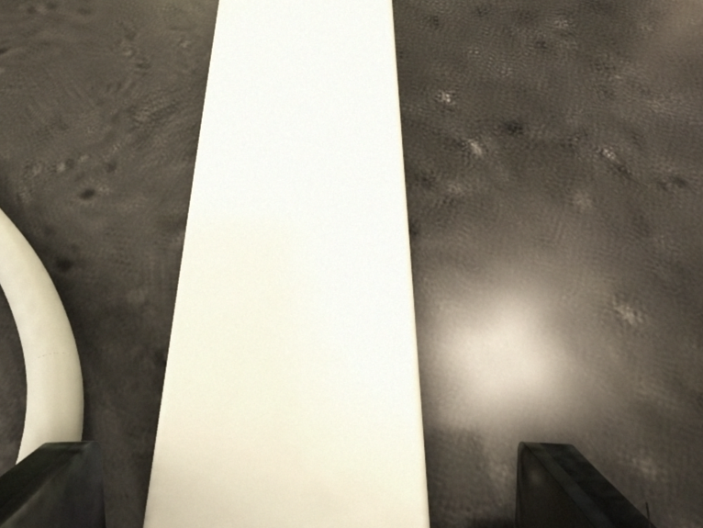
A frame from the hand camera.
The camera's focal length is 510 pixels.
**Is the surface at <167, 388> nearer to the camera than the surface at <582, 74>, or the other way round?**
The surface at <167, 388>.

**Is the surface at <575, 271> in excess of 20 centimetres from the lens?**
Nope.

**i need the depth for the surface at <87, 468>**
6.7 centimetres.

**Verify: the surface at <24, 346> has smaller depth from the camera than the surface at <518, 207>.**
Yep.

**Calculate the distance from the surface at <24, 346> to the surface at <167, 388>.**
4.3 centimetres.

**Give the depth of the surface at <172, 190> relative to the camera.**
13.0 centimetres.

